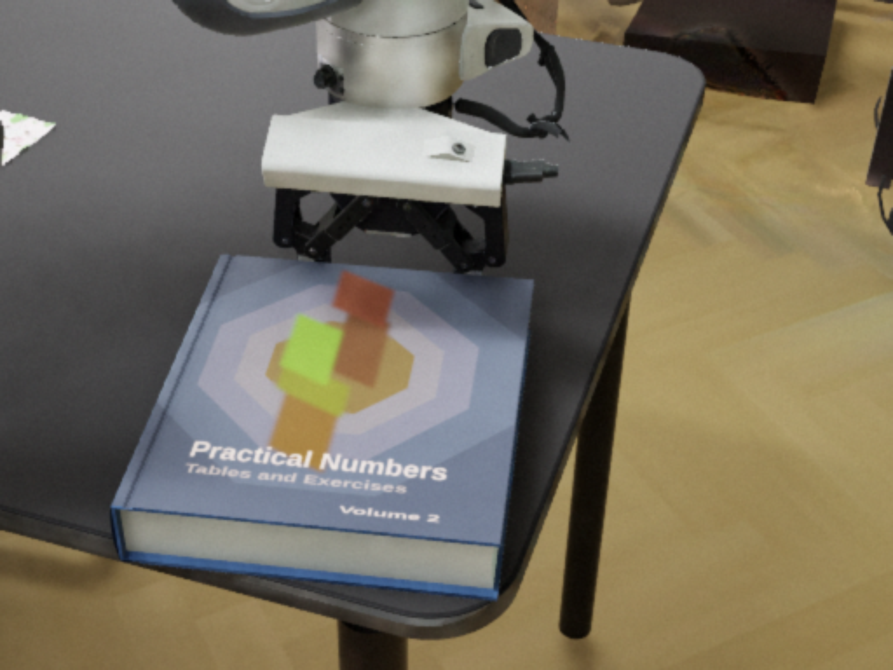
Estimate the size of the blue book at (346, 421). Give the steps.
Actual size ≈ 20.7 cm
Edge pixels: (157, 402), (517, 440)
Apparent size = sqrt((517 - 157)^2 + (440 - 402)^2) = 362 px
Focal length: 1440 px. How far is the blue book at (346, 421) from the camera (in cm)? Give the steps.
Distance from the camera = focal length * actual size / apparent size = 1440 * 20.7 / 362 = 82.3 cm
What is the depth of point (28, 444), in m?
0.854
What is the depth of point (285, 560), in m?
0.773
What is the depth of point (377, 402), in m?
0.824
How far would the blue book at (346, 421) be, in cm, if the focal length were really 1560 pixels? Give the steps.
Distance from the camera = focal length * actual size / apparent size = 1560 * 20.7 / 362 = 89.2 cm
